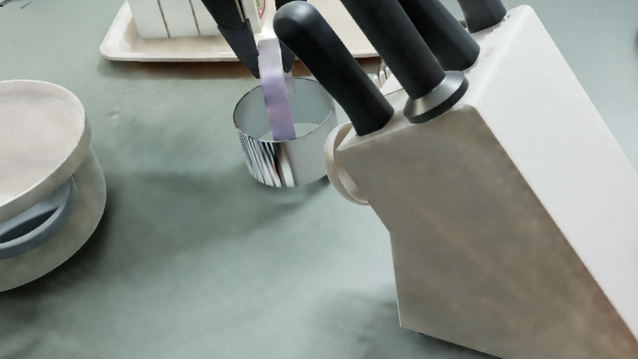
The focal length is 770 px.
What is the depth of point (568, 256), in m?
0.28
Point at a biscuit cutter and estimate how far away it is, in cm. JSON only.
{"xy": [289, 97], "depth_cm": 44.9}
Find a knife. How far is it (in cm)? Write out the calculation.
Position in the image: (366, 118)
Edges: (282, 6), (382, 127)
Size in pixels = √((382 − 282)² + (127 − 6)²) = 157 px
Actual size ≈ 5.5 cm
Depth = focal length × actual size / size in pixels = 770 × 5.5 / 157 = 27.0 cm
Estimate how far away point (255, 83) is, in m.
0.52
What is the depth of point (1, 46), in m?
0.58
